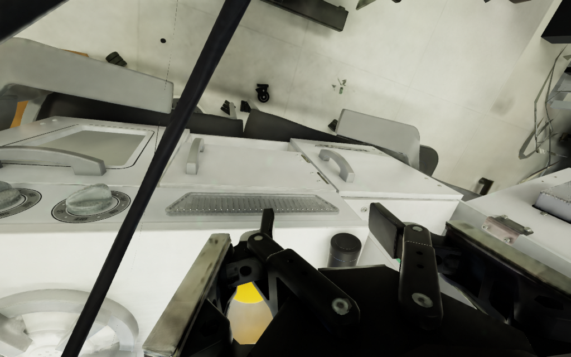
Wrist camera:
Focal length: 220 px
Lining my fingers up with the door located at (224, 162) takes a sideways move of 11.7 cm left.
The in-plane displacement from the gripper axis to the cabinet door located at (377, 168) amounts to 17.7 cm right and 4.1 cm down.
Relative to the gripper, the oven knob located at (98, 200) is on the left.
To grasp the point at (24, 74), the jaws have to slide left.
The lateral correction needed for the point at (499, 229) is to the right.
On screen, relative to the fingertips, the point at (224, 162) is higher.
